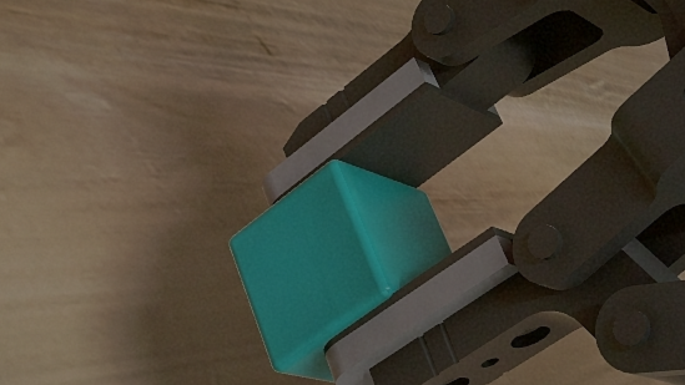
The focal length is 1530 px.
> Given point (x=3, y=111) and point (x=341, y=209), return the one closer to the camera.
point (x=341, y=209)
> How much distance lies between point (x=54, y=381) and point (x=336, y=74), point to point?
18.8cm
> Can you estimate how far point (x=208, y=233) is from point (x=116, y=163)?
2.7cm
> between point (x=589, y=300) and point (x=208, y=233) which is further from camera
point (x=208, y=233)
> point (x=336, y=74) further than 100cm from cam
no
> Which has the larger depth value, point (x=54, y=381) or point (x=116, y=163)?
point (x=116, y=163)
